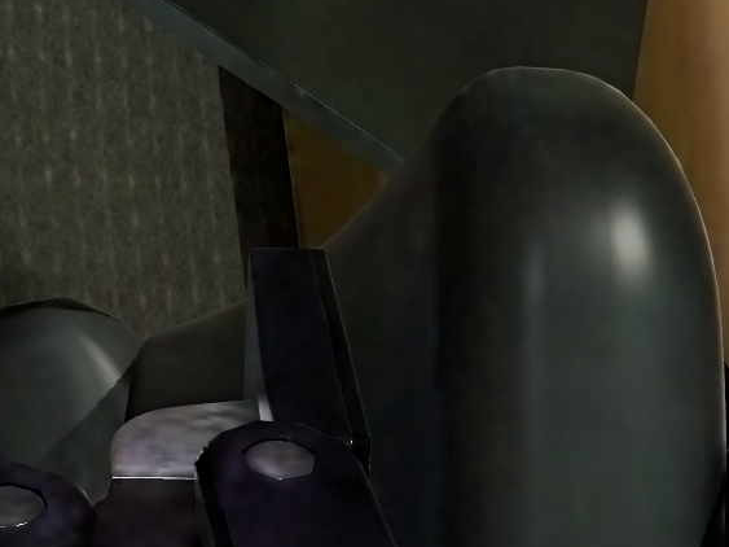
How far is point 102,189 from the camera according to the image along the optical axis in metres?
1.259

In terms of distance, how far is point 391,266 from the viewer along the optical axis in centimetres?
16.1

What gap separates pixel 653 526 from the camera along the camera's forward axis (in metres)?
0.128

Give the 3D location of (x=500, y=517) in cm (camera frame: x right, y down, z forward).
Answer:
(0.9, 1.6, 12.6)

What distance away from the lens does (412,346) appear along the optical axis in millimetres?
147

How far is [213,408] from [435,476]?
2.1cm

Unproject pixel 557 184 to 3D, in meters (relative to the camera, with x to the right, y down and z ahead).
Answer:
(0.013, -0.006, 0.131)

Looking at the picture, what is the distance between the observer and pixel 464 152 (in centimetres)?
13.5

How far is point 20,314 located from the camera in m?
0.343

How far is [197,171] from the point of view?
133.0 cm

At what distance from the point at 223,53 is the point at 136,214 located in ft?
3.241

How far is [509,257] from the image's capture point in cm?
12.9

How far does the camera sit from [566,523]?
0.414 ft

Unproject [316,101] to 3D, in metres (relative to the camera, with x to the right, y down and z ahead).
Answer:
(-0.008, -0.028, 0.307)
